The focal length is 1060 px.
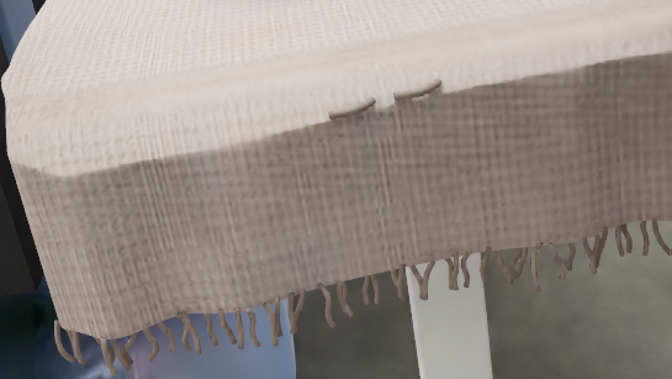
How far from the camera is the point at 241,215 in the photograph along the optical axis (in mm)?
820

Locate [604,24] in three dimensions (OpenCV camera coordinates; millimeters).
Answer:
(212, -130, 822)

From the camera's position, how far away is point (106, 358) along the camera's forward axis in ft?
2.76

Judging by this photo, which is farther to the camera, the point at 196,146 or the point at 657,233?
the point at 657,233

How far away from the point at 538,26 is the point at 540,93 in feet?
0.19

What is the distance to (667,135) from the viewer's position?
83.9cm

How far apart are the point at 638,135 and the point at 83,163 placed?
0.43 metres

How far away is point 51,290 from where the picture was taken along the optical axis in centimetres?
85.0

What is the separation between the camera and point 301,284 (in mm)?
855

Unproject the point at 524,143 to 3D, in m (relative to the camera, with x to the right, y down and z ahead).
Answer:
(0.149, -0.036, 0.830)

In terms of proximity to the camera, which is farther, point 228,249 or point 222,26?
point 222,26

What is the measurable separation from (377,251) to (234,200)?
0.13 meters

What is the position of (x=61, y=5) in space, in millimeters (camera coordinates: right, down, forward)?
(-274, -184, 1074)

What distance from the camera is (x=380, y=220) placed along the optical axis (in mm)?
846

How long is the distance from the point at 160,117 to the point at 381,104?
166 mm

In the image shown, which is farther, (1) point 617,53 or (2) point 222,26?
(2) point 222,26

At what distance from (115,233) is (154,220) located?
0.101 ft

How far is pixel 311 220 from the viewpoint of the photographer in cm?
83.6

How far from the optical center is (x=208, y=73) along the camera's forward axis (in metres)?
0.84

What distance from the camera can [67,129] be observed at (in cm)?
80.1

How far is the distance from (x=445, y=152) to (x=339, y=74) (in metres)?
0.10

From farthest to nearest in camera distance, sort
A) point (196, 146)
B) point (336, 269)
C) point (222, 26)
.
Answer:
point (222, 26) > point (336, 269) > point (196, 146)

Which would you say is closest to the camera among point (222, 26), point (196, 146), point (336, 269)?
point (196, 146)
